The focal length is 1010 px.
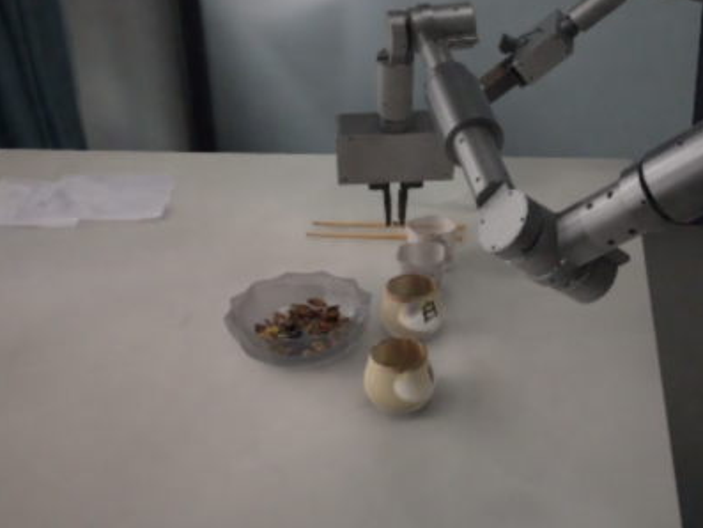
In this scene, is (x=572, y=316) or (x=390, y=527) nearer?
(x=390, y=527)

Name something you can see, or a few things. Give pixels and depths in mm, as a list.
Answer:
- white sheet (20, 206): 1724 mm
- translucent bowl (353, 303): 1297 mm
- loose sheet (115, 204): 1707 mm
- cream cup (401, 378): 1114 mm

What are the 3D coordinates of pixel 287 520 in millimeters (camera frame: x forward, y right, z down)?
(1002, -62, 250)

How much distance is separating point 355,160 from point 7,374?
0.503 meters

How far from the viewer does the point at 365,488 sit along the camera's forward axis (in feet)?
3.395

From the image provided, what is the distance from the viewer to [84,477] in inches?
42.59

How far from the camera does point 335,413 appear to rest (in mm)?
1149

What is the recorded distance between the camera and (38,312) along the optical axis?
1.400 m

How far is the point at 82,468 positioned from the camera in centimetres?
109.5

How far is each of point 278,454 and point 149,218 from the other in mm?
671

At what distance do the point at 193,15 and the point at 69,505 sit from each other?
2347 millimetres

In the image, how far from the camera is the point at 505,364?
1213mm

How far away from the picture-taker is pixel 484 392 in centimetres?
116.5

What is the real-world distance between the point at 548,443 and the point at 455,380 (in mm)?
154

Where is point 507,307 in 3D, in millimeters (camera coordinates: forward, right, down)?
(1329, 206, 57)

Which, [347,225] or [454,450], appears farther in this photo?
[347,225]

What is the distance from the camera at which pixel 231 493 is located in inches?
41.05

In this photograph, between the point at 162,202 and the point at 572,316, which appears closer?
the point at 572,316
